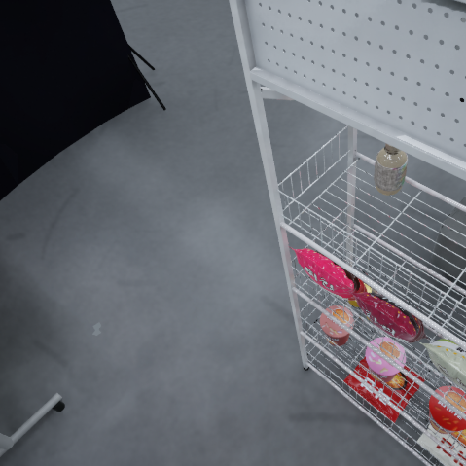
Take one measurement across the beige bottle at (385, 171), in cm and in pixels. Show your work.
Physical size ≈ 6.2 cm
Endpoints: (374, 170), (405, 175)
Size in pixels = sqrt((405 - 374)^2 + (175 - 170)^2) = 31 px
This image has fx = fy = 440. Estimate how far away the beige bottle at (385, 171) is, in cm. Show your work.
Distance = focal length * physical size / size in pixels = 440 * 6.2 / 31 = 88.0 cm
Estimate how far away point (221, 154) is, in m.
2.331
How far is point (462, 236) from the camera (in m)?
1.557
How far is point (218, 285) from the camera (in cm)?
182.7
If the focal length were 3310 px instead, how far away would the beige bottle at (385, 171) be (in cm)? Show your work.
Distance = focal length * physical size / size in pixels = 3310 * 6.2 / 31 = 662.0 cm
